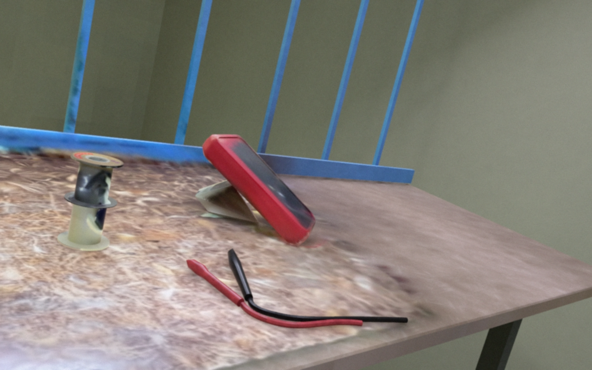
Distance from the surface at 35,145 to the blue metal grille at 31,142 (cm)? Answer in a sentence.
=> They're about 0.8 cm apart.
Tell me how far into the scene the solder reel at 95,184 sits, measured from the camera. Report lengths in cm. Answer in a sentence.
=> The depth is 52.7 cm.
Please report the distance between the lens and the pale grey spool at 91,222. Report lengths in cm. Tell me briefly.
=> Looks like 53.8 cm.
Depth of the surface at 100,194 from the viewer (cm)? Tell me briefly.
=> About 53.3 cm.
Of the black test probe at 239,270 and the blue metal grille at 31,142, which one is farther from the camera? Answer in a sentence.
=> The blue metal grille is more distant.
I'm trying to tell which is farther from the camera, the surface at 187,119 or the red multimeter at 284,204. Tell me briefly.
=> Farther: the surface at 187,119
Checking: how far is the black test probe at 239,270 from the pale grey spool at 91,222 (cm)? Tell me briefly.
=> approx 16.2 cm
